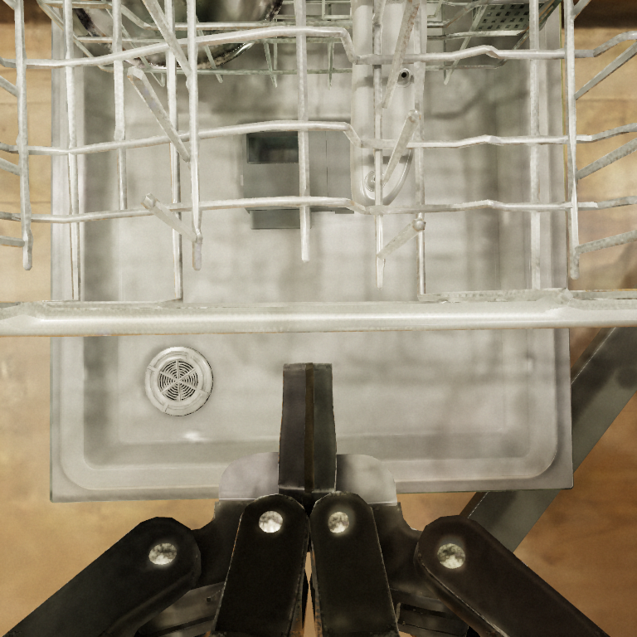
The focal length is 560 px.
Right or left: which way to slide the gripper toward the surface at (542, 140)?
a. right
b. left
a. right
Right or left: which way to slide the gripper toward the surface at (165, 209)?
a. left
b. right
a. left
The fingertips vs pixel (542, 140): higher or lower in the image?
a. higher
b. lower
b. lower
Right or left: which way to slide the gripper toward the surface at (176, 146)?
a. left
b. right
a. left
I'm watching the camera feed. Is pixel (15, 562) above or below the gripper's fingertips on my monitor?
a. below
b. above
a. below
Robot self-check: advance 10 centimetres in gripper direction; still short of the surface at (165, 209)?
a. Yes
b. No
b. No
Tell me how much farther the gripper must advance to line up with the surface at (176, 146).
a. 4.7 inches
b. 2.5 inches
a. 4.7 inches
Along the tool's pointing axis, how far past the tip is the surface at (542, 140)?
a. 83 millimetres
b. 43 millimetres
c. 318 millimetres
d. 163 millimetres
d. 163 millimetres
